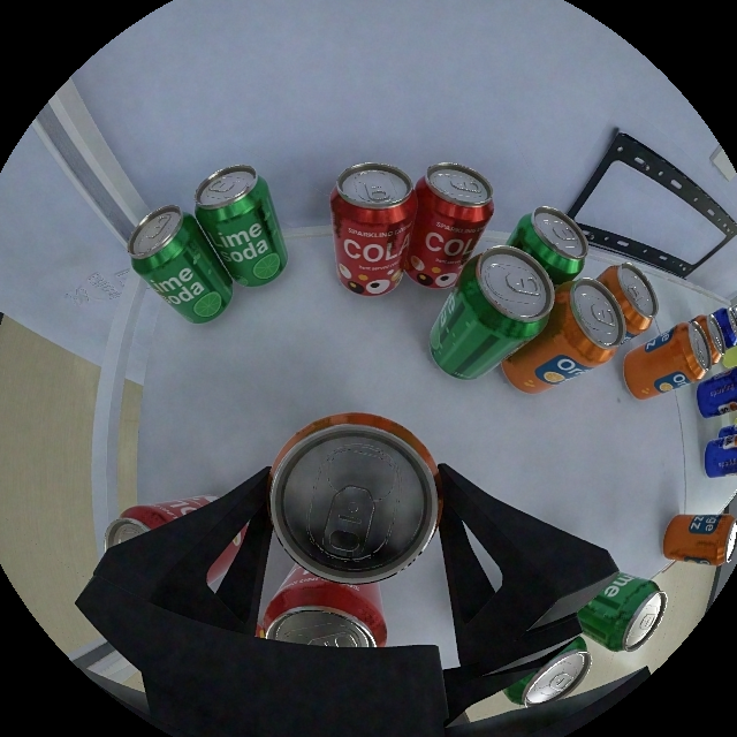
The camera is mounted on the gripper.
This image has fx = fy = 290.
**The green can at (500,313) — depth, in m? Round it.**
0.15 m

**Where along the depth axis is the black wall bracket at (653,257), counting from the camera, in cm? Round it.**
33 cm

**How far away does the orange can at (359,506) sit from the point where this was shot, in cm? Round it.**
8 cm

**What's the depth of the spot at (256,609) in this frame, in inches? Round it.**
3 in

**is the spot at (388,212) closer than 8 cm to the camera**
No

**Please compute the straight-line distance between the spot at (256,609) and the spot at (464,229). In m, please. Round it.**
0.25 m

